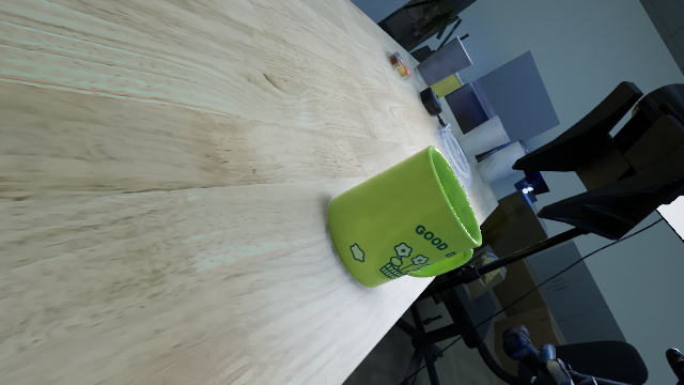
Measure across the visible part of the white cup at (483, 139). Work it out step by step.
Physical span ≈ 7.6 cm
Edge pixels: (477, 127), (489, 150)
Apparent span = sqrt((489 - 477)^2 + (150 - 127)^2) = 26 px
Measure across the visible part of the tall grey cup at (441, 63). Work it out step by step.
Physical span ≈ 7.1 cm
Edge pixels: (435, 52), (448, 76)
Apparent span = sqrt((448 - 435)^2 + (76 - 52)^2) = 27 px
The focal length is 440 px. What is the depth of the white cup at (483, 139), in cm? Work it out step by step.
Distance from the camera = focal length * physical span / apparent span = 440 * 7.6 / 26 = 128.6 cm
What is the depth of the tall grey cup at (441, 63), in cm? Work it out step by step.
Distance from the camera = focal length * physical span / apparent span = 440 * 7.1 / 27 = 115.7 cm
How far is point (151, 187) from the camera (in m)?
0.211
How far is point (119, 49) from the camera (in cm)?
23.5
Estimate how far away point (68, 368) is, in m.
0.145
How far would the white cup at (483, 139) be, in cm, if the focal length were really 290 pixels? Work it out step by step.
Distance from the camera = focal length * physical span / apparent span = 290 * 7.6 / 26 = 84.8 cm
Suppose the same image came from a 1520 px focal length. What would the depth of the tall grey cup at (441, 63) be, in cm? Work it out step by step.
Distance from the camera = focal length * physical span / apparent span = 1520 * 7.1 / 27 = 399.7 cm
